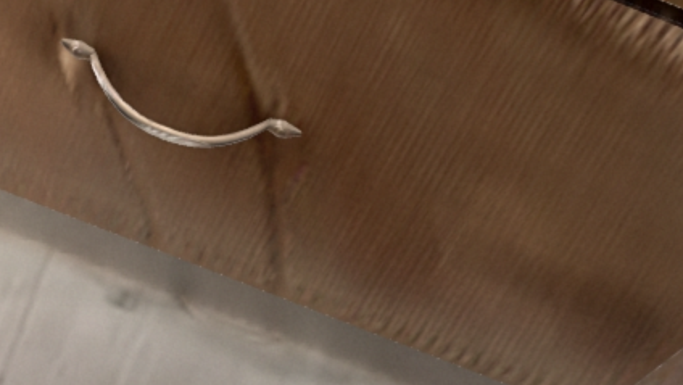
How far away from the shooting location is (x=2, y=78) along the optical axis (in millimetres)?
810

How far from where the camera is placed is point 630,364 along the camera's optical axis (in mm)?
878

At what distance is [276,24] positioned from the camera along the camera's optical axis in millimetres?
703

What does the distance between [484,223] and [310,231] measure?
0.326 ft

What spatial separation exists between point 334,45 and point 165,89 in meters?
0.104

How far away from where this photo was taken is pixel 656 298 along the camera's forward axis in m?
0.810

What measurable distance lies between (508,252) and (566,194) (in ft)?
0.228

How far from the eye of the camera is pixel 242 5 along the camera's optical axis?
698 millimetres

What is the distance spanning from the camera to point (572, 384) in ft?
3.016

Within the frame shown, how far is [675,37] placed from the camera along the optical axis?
0.634 meters

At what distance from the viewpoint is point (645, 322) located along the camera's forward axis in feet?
2.737

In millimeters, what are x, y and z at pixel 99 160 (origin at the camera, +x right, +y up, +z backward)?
(-119, 16, -855)

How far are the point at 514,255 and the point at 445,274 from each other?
5.0 cm

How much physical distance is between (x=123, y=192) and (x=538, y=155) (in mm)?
243

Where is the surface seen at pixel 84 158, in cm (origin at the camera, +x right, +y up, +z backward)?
(-12.7, 1.7, -85.8)

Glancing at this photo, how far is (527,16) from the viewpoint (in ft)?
2.129

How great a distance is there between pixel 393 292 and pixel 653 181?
201mm

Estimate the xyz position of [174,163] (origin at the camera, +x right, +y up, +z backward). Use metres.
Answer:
(-0.080, 0.014, -0.834)
